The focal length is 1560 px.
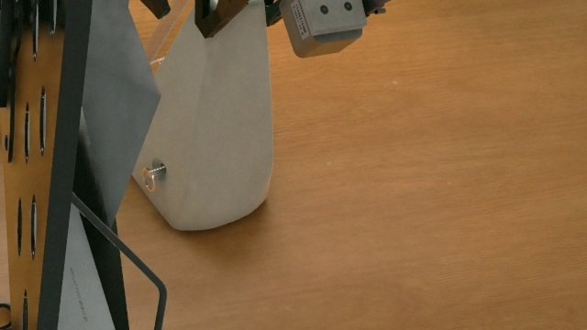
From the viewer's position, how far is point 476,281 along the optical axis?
1203mm

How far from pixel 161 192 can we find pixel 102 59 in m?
0.535

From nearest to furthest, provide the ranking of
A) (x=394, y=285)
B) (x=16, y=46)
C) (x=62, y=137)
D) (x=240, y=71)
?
1. (x=62, y=137)
2. (x=16, y=46)
3. (x=240, y=71)
4. (x=394, y=285)

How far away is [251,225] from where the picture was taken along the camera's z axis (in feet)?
3.926

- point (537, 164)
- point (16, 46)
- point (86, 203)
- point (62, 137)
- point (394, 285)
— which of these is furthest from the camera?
point (537, 164)

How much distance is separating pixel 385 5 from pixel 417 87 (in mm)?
96

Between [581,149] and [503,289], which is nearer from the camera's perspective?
[503,289]

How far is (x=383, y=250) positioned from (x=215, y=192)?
143 mm

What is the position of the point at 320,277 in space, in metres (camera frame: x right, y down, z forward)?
(0.020, 0.085, 1.178)

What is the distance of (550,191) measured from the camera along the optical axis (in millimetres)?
1277

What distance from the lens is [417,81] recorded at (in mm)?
1327

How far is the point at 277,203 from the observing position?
121.4 cm

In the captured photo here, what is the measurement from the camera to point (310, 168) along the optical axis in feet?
4.080

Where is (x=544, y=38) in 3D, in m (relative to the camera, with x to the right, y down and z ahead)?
(0.223, -0.113, 1.390)

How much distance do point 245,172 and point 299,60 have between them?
0.180 meters

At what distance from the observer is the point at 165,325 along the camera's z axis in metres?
1.125

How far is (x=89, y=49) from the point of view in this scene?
2.143 feet

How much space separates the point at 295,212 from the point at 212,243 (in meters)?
0.075

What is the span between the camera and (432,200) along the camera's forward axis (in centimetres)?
124.7

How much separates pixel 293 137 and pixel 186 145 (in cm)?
15.6

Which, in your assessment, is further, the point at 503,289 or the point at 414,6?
the point at 414,6

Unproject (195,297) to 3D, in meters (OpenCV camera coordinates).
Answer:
(-0.072, 0.097, 1.145)

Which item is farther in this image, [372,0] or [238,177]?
[238,177]
